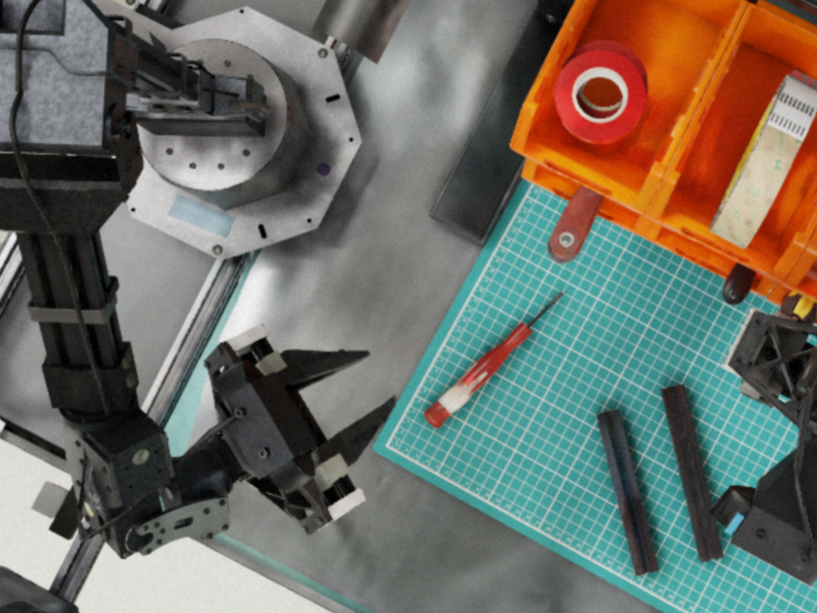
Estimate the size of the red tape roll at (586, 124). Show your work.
Real size ≈ 6.2 cm
Edge pixels: (599, 50), (599, 143)
Size in the image = 143 - 50 = 93 px
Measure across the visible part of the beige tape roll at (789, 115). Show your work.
Real size ≈ 12.0 cm
Edge pixels: (727, 240), (808, 77)
Size in the image = √((808 - 727)² + (240 - 77)²) = 182 px
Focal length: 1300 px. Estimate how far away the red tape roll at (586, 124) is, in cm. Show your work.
Distance = focal length · real size / size in the image = 1300 · 6.2 / 93 = 86.7 cm
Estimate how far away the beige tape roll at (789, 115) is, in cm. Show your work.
Distance = focal length · real size / size in the image = 1300 · 12.0 / 182 = 85.7 cm
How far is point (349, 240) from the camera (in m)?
1.15
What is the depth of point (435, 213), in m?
1.13
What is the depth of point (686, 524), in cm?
112.5
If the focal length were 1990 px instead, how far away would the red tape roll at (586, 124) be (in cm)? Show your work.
Distance = focal length · real size / size in the image = 1990 · 6.2 / 93 = 132.7 cm
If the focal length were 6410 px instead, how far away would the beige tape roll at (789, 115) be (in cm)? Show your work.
Distance = focal length · real size / size in the image = 6410 · 12.0 / 182 = 422.6 cm
